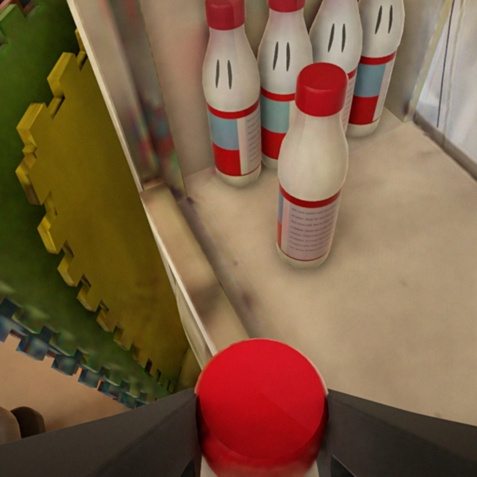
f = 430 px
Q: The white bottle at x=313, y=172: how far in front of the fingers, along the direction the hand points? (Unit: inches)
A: 5.9 in
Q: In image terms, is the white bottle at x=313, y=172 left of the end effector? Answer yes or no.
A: no
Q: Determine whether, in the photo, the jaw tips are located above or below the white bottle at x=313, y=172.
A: below
